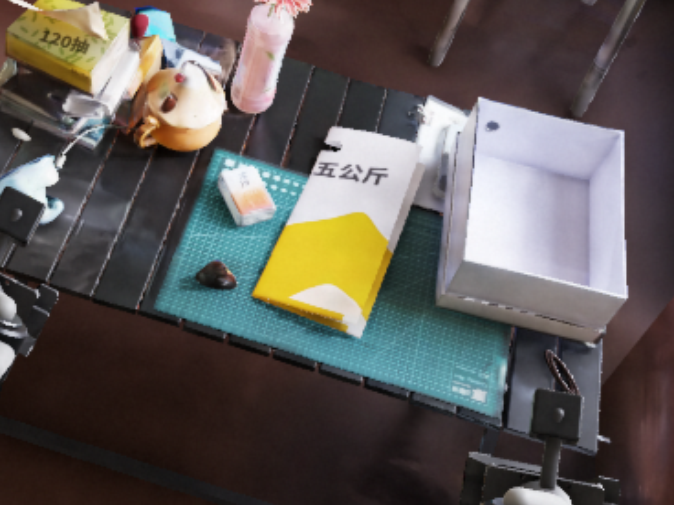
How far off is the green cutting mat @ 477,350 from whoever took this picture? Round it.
147 cm

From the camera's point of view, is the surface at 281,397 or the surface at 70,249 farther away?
the surface at 281,397

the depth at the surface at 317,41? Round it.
249 cm

